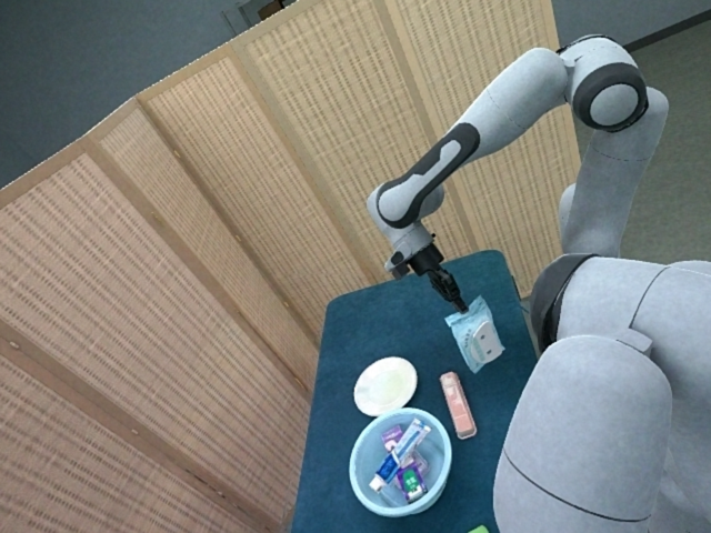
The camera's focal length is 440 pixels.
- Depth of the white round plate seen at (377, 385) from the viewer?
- About 1.33 metres.
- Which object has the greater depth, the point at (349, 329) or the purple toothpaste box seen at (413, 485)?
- The point at (349, 329).
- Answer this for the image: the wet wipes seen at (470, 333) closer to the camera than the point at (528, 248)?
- Yes.
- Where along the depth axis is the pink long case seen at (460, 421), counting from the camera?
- About 1.11 metres.
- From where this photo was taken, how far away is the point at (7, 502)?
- About 1.09 metres.
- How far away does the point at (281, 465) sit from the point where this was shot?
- About 1.86 metres.
